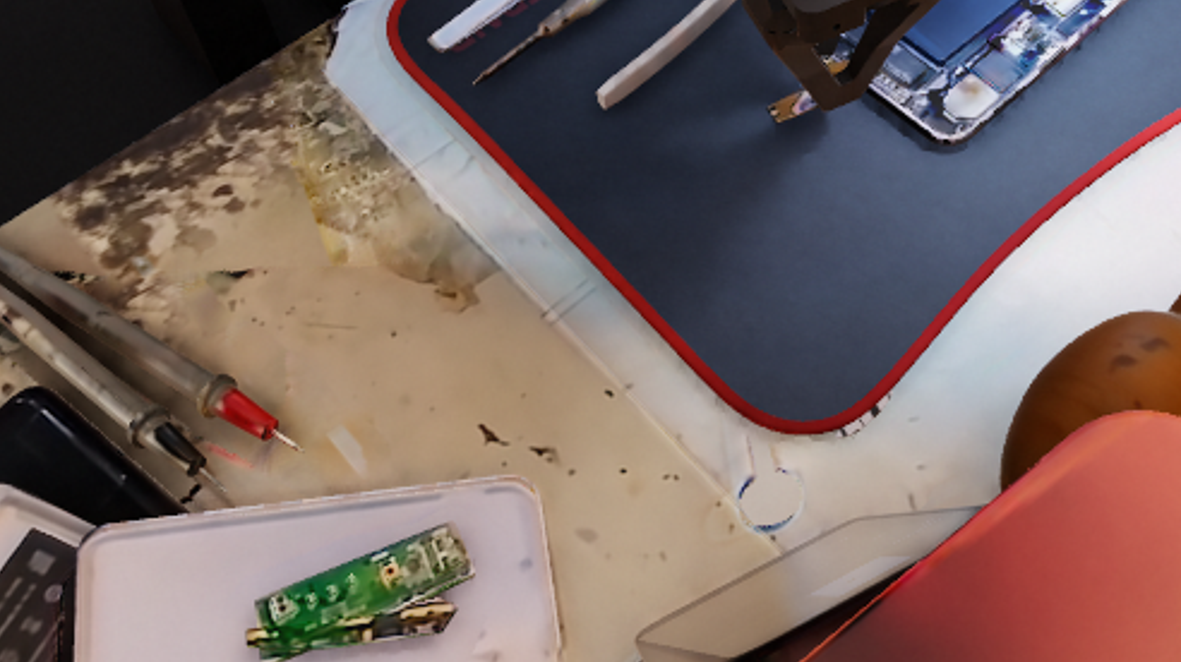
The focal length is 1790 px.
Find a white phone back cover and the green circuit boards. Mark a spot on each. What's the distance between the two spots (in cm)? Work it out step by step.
White phone back cover: pixel (171, 576), depth ≈ 52.6 cm
Green circuit boards: pixel (342, 593), depth ≈ 52.4 cm
Gap in the image plane ≈ 5.1 cm
Depth gap = 52.6 - 52.4 = 0.2 cm
Distance = √(gap in the image plane² + depth gap²) = √(5.1² + 0.2²) = 5.1 cm
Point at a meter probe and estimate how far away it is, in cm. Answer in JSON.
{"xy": [20, 320], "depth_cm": 58.1}
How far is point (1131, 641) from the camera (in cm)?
30.2
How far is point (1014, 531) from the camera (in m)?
0.313
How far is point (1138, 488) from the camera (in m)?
0.316
